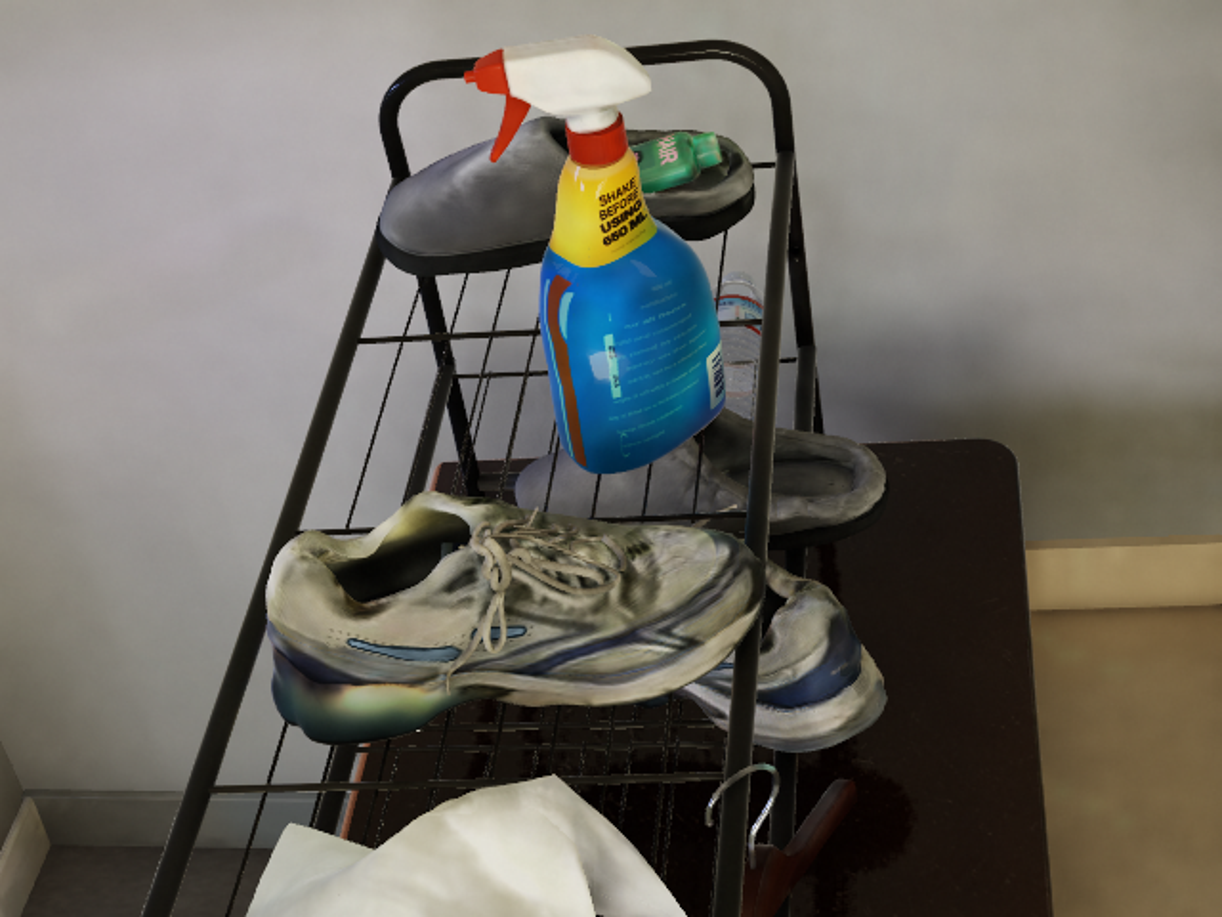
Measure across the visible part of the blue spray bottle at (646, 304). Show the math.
Physical span ≈ 10.2 cm
Endpoints: (540, 323), (711, 294)
Span in the image = sqrt((711 - 540)^2 + (323 - 294)^2) = 173 px
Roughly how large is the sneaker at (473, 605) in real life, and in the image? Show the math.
Physical span ≈ 26.5 cm
Endpoints: (267, 636), (761, 563)
Span in the image = sqrt((761 - 267)^2 + (636 - 563)^2) = 499 px
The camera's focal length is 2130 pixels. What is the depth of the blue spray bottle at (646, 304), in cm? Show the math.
Distance = focal length * physical span / span in the image = 2130 * 10.2 / 173 = 125.6 cm
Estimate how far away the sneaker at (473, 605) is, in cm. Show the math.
Distance = focal length * physical span / span in the image = 2130 * 26.5 / 499 = 113.1 cm
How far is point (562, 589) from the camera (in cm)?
111.1
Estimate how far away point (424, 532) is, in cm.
115.6
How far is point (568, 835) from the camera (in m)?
1.026
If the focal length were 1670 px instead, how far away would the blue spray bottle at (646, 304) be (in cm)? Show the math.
Distance = focal length * physical span / span in the image = 1670 * 10.2 / 173 = 98.5 cm
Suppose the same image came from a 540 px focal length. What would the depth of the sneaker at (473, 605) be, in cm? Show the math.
Distance = focal length * physical span / span in the image = 540 * 26.5 / 499 = 28.7 cm
